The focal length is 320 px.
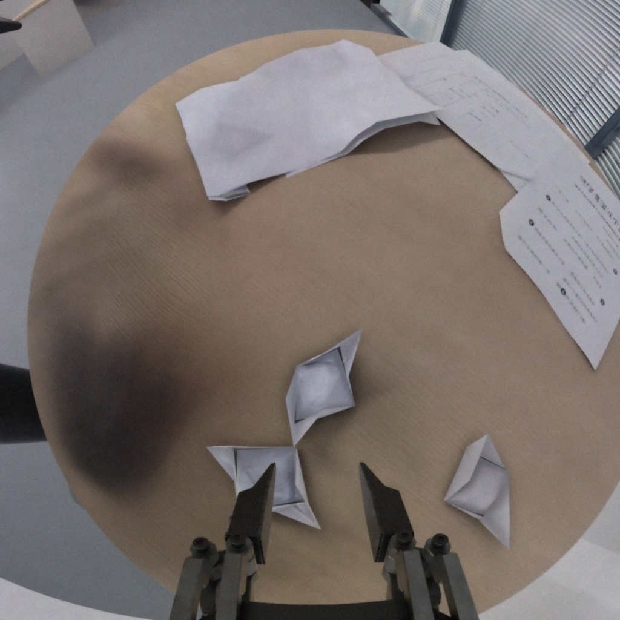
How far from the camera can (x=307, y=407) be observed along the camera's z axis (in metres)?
0.23

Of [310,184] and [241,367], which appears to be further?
[310,184]

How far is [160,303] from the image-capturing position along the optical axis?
26.9 cm

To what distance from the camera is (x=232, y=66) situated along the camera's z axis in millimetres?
366

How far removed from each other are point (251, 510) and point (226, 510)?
14.7 centimetres

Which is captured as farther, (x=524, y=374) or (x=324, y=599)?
(x=524, y=374)

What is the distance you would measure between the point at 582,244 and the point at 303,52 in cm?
44.9

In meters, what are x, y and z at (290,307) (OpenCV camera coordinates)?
(-0.016, -0.002, 0.267)

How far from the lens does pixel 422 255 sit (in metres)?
0.28

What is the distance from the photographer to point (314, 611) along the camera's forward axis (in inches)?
2.49

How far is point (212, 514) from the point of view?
22.0 centimetres

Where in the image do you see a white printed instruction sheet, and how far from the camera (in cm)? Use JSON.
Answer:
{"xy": [571, 220], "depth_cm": 29.3}

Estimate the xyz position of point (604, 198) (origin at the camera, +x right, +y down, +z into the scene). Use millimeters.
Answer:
(435, -165, 304)

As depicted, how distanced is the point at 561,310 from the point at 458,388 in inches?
6.08

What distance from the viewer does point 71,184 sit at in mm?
314

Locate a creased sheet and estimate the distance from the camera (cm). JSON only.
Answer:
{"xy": [323, 100], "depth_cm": 33.1}

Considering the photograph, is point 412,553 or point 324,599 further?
point 324,599

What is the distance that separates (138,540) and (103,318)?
0.714ft

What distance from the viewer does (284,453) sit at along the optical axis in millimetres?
226
